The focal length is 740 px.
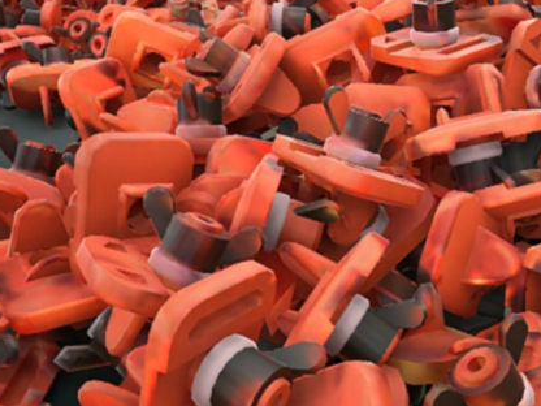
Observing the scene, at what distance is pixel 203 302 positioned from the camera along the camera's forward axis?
0.122m

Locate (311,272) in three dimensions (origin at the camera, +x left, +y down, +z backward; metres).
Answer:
(-0.009, 0.015, -0.160)

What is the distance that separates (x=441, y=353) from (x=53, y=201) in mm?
119

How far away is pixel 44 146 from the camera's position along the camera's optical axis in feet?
0.779

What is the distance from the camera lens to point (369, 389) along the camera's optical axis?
12.6cm

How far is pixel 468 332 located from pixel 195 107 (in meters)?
0.096

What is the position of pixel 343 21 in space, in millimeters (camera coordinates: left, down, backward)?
(-22, -54, -222)

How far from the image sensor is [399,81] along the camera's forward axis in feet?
0.695

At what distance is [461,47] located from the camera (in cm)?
20.3

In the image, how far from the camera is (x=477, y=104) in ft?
0.641

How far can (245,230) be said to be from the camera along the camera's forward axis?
0.156 m

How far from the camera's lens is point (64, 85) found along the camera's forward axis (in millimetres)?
268

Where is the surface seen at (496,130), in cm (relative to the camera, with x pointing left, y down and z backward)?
(-5.3, -1.7, -17.1)

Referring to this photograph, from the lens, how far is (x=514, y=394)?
130 mm

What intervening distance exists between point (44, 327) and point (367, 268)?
7.1 cm
